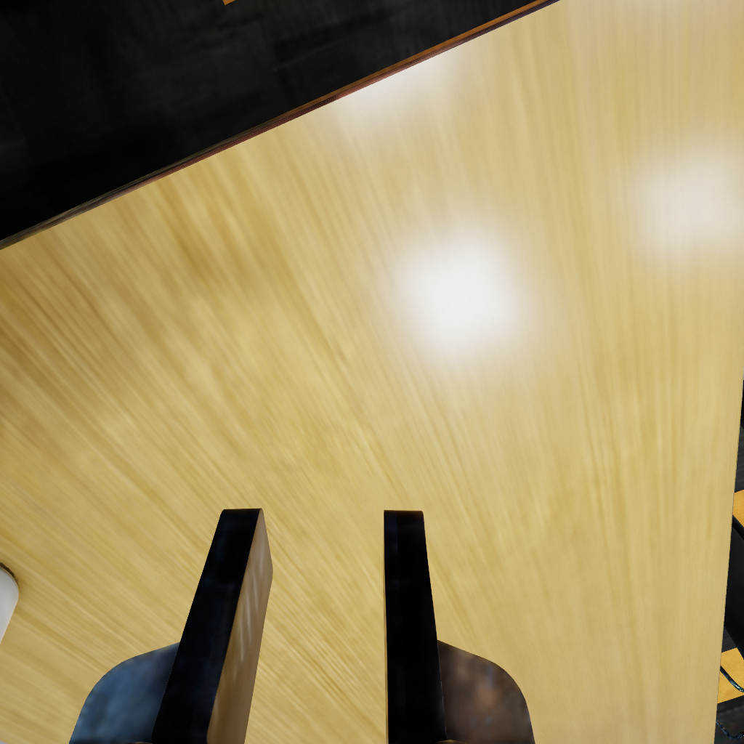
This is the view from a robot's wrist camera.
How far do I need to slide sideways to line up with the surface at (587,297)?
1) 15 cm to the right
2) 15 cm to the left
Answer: 1)
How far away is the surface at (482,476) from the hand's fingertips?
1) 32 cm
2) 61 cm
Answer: 1)
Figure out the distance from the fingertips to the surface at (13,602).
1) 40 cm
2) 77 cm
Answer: 1)
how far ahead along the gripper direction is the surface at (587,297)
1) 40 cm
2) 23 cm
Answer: 2)
